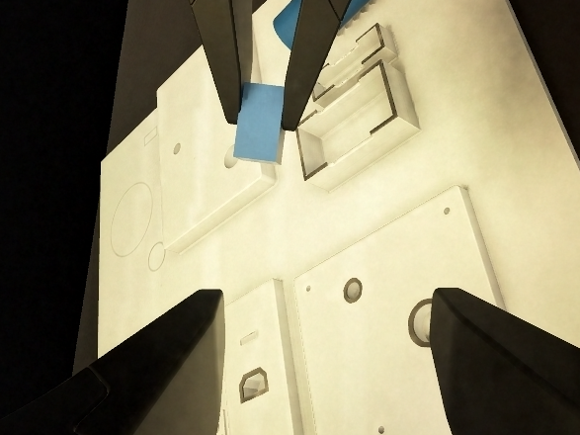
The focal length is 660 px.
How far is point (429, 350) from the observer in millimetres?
289

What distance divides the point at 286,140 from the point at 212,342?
33.2 cm

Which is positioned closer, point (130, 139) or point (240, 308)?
point (240, 308)

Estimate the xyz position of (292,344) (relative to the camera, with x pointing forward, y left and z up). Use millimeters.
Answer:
(363, -2, -70)

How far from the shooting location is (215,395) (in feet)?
0.320

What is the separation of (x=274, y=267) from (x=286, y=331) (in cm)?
4.4

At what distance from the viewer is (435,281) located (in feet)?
0.973

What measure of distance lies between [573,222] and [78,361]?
427mm

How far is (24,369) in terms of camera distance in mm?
873

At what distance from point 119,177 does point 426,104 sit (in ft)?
1.063

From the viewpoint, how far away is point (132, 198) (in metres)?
0.549

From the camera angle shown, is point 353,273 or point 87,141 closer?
point 353,273

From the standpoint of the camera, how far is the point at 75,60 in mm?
1040

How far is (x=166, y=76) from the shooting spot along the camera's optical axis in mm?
583

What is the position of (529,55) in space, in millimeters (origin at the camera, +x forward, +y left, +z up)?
(304, -109, 74)

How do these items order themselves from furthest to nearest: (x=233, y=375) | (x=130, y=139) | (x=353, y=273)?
(x=130, y=139) > (x=233, y=375) > (x=353, y=273)

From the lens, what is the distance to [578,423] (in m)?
0.065

